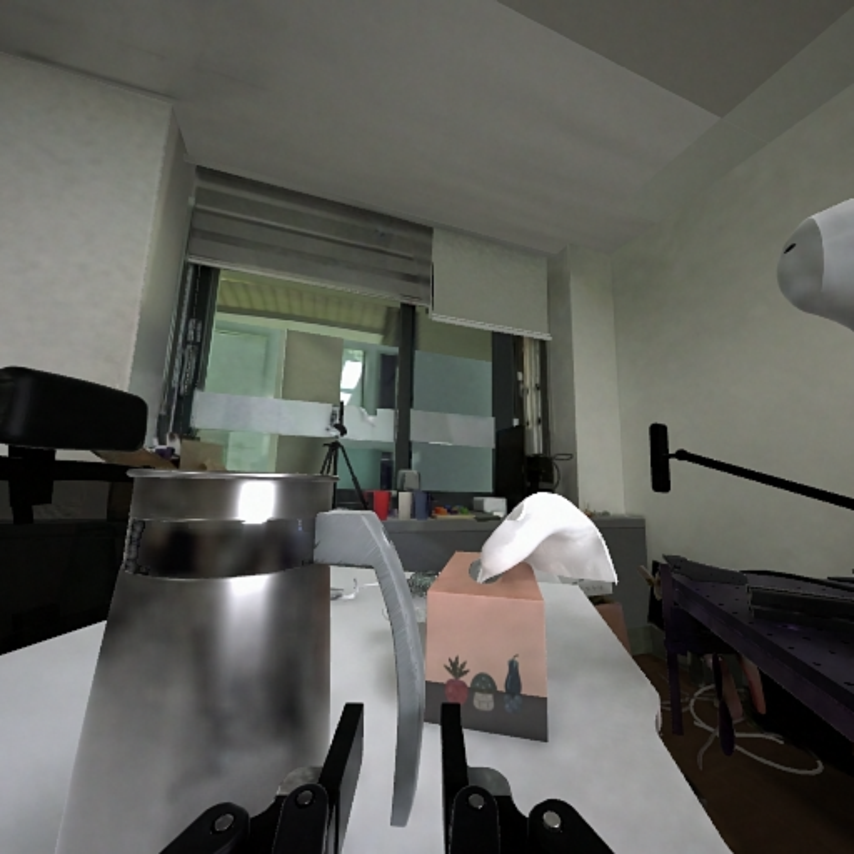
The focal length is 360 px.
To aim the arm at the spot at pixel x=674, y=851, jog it 7in right and 6in down.
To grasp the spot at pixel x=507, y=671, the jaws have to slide right.
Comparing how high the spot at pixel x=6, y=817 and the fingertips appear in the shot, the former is lower.
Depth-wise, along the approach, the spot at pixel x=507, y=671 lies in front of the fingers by 8in.
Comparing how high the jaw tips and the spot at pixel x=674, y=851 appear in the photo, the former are higher.
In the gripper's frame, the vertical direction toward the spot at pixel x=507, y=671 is down.
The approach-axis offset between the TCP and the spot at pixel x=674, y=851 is 4in.
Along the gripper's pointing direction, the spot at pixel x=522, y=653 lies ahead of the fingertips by 8in.
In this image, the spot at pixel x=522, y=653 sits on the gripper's right.
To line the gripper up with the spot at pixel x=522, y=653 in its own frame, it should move 4in right and 3in down.
